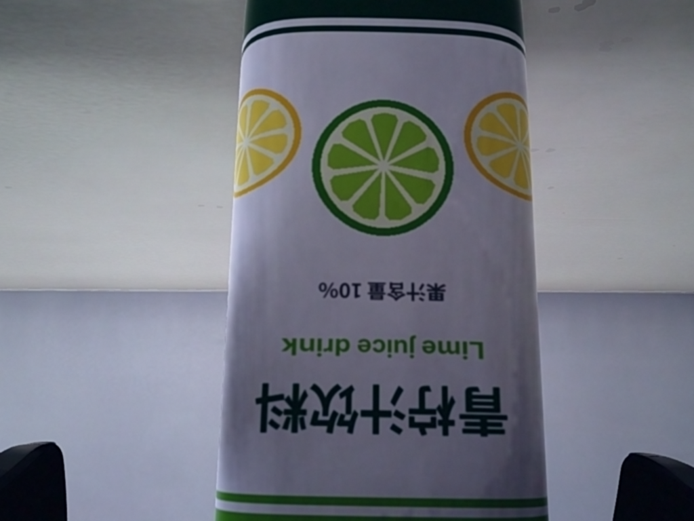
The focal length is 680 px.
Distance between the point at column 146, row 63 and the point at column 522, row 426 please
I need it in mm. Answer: 150 mm
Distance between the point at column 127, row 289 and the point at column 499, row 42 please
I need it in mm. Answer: 432 mm
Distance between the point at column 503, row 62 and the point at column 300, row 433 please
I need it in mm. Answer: 75 mm
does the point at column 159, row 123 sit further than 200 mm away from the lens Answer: Yes
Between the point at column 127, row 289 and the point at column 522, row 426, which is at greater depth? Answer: The point at column 127, row 289
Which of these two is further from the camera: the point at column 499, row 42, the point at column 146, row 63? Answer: The point at column 146, row 63
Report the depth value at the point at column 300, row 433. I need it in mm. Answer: 106 mm
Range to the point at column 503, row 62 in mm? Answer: 125 mm
